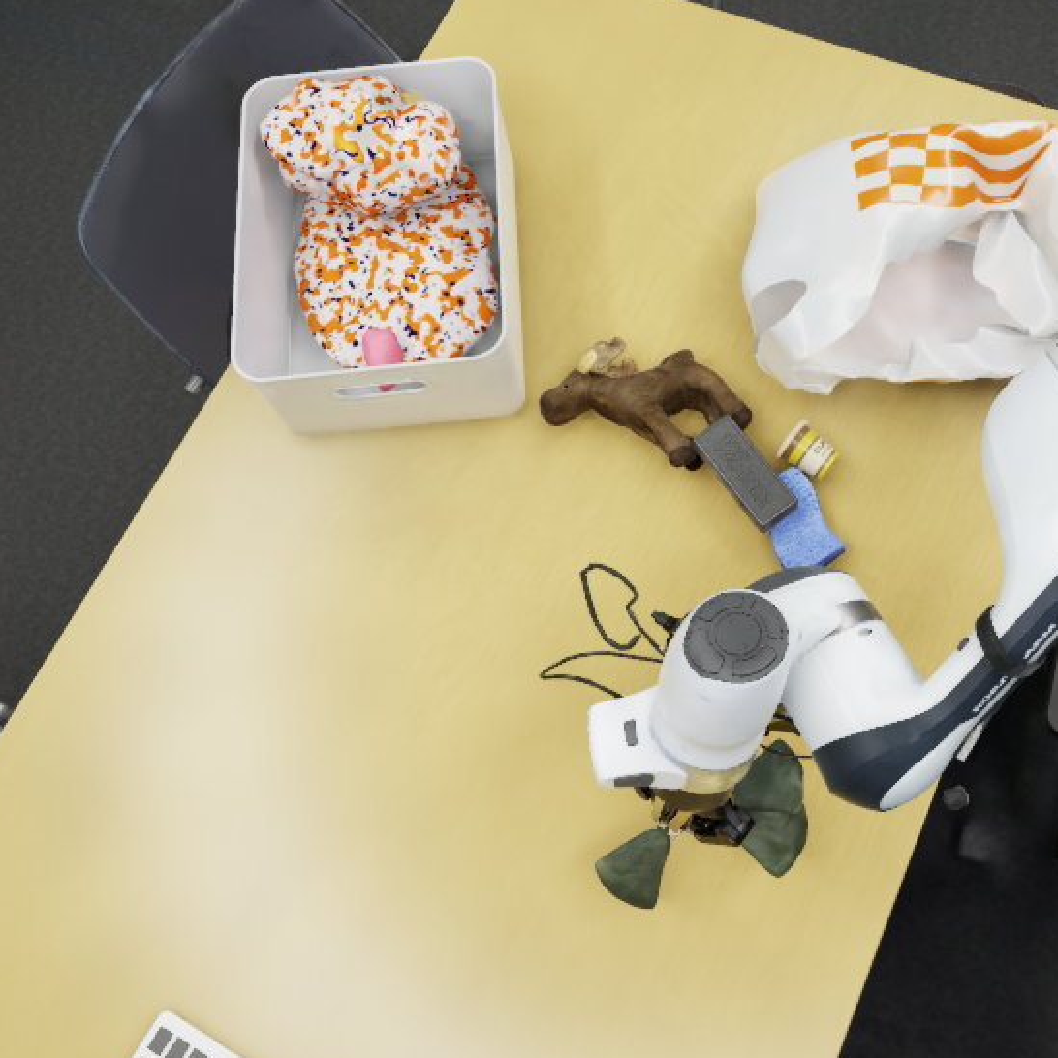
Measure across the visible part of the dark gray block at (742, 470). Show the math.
Actual size ≈ 12.9 cm
Edge pixels: (707, 426), (782, 520)
Apparent size = sqrt((782 - 707)^2 + (520 - 426)^2) = 120 px
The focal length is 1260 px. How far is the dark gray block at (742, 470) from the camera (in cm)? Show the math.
Depth = focal length * actual size / apparent size = 1260 * 12.9 / 120 = 135.4 cm
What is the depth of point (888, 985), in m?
2.132
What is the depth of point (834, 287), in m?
1.289
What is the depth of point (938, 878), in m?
2.186
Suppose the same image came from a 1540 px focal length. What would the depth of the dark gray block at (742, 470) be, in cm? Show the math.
Depth = focal length * actual size / apparent size = 1540 * 12.9 / 120 = 165.6 cm
